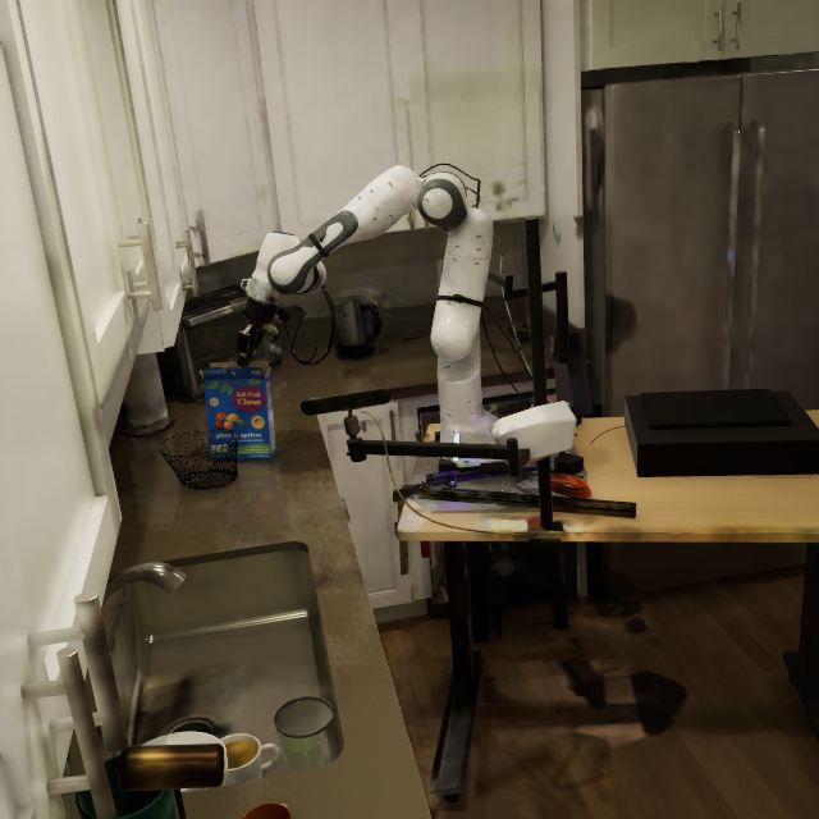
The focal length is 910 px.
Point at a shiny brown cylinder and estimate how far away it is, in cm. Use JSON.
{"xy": [169, 769], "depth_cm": 98.3}
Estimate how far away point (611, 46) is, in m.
2.735
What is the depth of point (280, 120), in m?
2.901
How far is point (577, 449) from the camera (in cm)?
246.7
